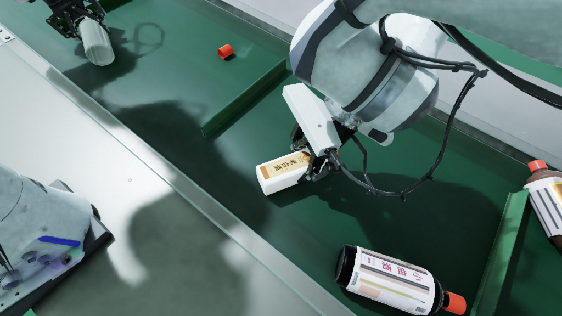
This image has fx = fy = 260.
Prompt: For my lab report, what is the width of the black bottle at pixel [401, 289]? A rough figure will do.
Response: Somewhere near 7 centimetres.

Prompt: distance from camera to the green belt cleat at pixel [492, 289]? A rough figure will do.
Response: Around 45 centimetres.

